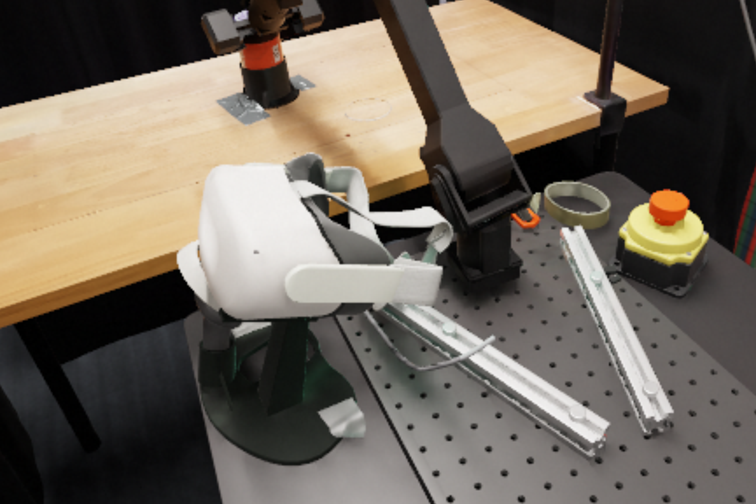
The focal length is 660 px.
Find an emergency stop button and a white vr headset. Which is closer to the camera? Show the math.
Emergency stop button: at (662, 224), depth ≈ 71.8 cm
White vr headset: at (287, 272), depth ≈ 49.6 cm
Compare the depths: 49.6 < 71.8
Answer: white vr headset
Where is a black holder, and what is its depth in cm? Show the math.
Pixel: (266, 95)
Opposite edges: (243, 87), (290, 80)
Span in pixels = √((290 − 243)² + (87 − 80)²) = 48 px
Physical span ≈ 8.0 cm
Distance = focal length × physical span ÷ span in pixels = 660 × 8.0 ÷ 48 = 110.0 cm
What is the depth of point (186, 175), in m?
0.962
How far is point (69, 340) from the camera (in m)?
1.792
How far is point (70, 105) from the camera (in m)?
1.184
